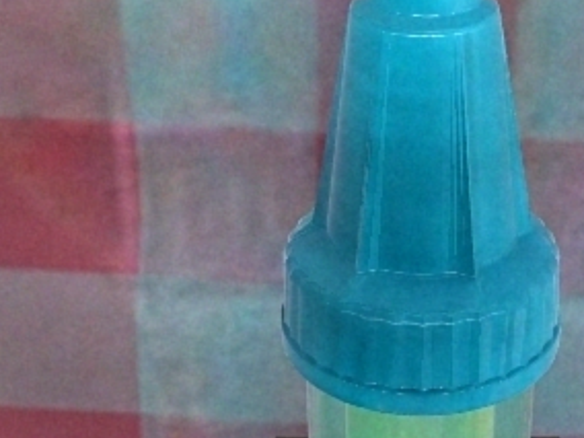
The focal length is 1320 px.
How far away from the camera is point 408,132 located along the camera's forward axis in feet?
0.419

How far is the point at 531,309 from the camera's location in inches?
5.33

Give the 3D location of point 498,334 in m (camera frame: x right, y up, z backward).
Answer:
(0.021, -0.012, -0.133)

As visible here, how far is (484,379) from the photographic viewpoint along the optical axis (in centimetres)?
13.5

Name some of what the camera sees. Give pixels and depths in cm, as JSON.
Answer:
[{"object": "water pump", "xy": [395, 344], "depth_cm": 13.2}]

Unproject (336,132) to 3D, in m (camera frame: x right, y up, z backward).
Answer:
(0.005, 0.009, -0.137)

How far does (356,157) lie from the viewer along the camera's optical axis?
13.2 centimetres

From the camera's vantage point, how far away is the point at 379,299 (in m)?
0.133

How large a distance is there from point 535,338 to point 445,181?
2.1 cm

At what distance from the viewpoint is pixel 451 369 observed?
0.437 ft

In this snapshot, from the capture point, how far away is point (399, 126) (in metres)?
0.128

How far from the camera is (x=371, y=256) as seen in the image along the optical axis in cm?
13.4

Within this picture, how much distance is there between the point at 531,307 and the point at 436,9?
0.107 feet
